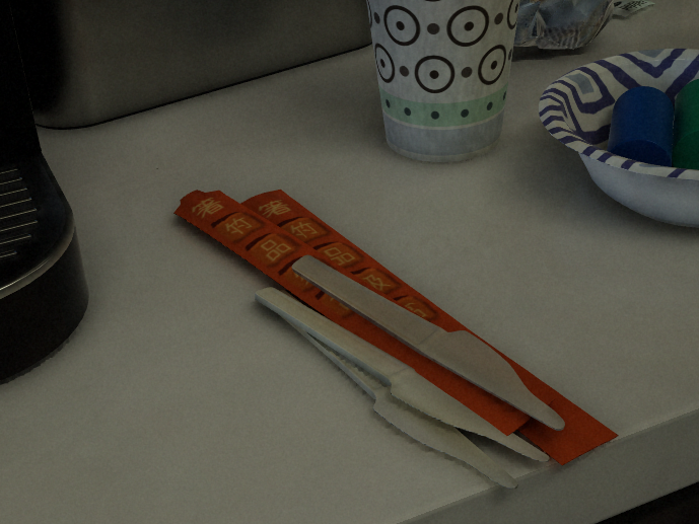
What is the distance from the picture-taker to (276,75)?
0.690 m

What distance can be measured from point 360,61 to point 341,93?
0.165 feet

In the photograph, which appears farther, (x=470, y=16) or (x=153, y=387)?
(x=470, y=16)

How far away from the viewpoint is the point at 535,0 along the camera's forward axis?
0.690 m

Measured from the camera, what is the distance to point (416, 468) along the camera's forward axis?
38.4 centimetres

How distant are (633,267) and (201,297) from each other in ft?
0.610

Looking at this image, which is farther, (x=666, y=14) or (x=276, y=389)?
(x=666, y=14)

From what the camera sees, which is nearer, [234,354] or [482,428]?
[482,428]

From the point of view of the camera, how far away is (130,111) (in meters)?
0.647

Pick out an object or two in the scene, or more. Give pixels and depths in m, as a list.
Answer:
- crumpled wrapper [566,10]: 0.684 m
- disposable knife [391,315]: 0.442 m

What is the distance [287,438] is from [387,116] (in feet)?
0.766

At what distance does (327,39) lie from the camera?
0.700 metres

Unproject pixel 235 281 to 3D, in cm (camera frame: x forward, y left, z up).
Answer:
(49.1, 5.0, -0.8)

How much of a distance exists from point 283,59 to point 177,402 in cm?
32.3

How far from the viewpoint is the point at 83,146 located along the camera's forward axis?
618 millimetres

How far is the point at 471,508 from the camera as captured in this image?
0.376m

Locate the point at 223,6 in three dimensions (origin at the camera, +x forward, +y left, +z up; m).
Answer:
(0.651, 0.073, 0.149)

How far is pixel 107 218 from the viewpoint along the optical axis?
1.791 feet
